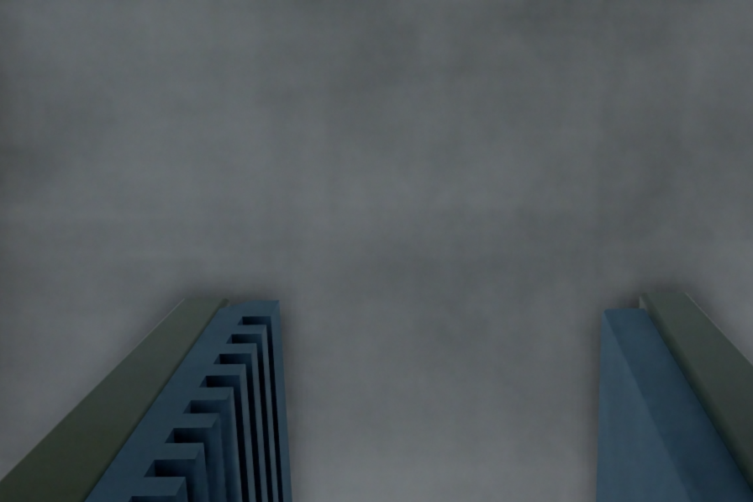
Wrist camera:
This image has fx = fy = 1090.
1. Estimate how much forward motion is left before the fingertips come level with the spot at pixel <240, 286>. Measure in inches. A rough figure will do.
1in
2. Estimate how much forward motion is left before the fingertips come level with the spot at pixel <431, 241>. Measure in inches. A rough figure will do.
1in
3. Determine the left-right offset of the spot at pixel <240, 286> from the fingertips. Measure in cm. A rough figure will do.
2cm left
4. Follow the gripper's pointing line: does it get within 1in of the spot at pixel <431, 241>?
Yes
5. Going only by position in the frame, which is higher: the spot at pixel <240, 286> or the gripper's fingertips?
The spot at pixel <240, 286>
